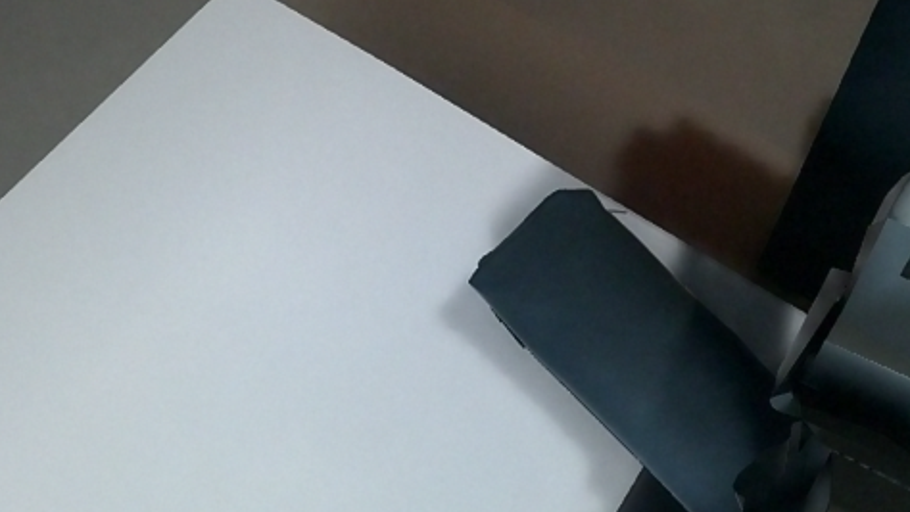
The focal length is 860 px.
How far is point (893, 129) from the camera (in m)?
0.86
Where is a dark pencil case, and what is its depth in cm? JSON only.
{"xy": [657, 365], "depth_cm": 40.1}
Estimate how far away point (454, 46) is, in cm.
147.0
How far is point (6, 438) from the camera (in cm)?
45.8
